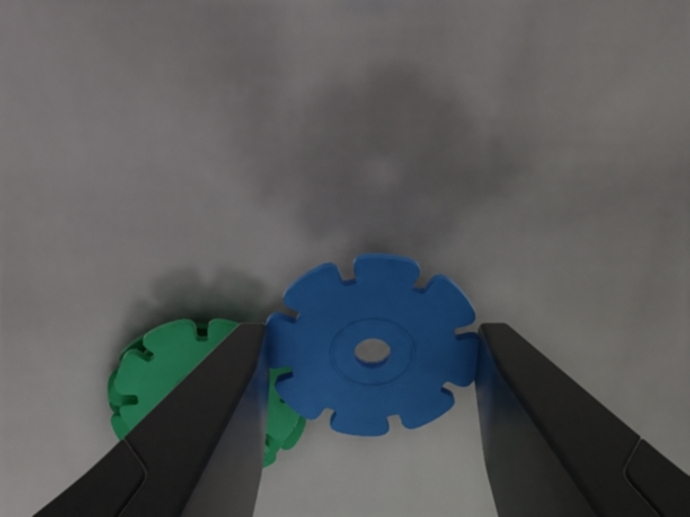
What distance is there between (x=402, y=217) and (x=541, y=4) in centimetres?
4.0

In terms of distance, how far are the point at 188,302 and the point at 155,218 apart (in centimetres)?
1.7

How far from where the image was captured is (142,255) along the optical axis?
0.137m

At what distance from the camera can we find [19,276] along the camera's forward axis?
13.9 cm

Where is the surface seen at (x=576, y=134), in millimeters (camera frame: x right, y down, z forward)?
(37, -20, 127)

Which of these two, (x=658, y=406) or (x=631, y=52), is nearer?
(x=631, y=52)

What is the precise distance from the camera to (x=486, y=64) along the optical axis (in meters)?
0.121

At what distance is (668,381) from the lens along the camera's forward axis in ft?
0.502

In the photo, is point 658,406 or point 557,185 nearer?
point 557,185

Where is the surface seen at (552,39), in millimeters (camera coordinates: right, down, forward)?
(31, -33, 120)

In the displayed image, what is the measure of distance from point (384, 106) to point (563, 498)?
6.5 centimetres

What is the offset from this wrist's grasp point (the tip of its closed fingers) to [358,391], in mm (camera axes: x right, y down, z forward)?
(-1, 6, 1)

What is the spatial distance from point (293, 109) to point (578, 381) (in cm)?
7.5

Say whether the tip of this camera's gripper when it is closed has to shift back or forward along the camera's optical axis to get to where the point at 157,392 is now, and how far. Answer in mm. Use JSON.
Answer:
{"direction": "forward", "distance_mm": 19}

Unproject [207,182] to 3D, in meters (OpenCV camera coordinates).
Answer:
(-0.022, -0.012, 0.131)

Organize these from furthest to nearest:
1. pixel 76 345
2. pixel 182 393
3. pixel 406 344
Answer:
pixel 76 345 → pixel 406 344 → pixel 182 393

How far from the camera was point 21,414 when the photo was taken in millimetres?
155

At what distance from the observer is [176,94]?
12.3 centimetres

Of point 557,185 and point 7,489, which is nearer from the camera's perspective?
point 557,185

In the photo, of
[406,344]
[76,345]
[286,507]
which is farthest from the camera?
[286,507]

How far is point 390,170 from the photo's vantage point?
0.130 m

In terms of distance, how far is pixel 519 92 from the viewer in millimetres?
124

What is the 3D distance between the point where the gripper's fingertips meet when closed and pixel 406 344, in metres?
0.007

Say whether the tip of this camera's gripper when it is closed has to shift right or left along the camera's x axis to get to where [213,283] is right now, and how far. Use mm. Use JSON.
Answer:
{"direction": "left", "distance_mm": 26}

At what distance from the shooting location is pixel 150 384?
0.142 metres

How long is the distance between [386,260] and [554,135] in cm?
3.7

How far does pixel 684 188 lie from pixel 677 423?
5.2 centimetres
